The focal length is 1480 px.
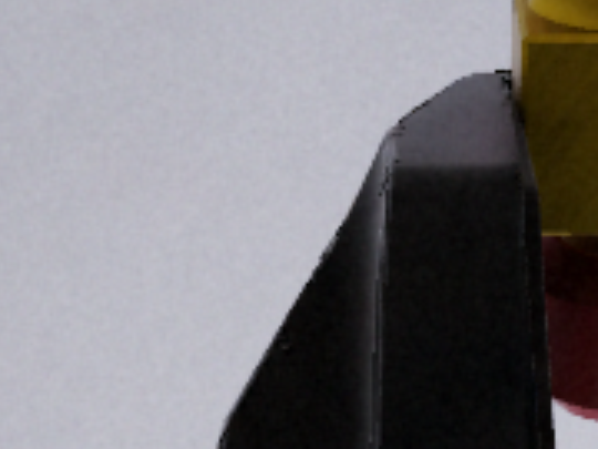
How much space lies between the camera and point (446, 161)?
0.261 ft

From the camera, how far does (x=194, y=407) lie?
3.539 ft

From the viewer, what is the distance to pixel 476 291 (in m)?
0.07

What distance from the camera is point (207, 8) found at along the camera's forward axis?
0.99 metres

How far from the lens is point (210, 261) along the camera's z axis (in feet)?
3.46

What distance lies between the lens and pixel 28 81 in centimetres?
88.0

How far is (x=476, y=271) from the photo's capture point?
0.234ft

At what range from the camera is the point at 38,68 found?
88.3 centimetres
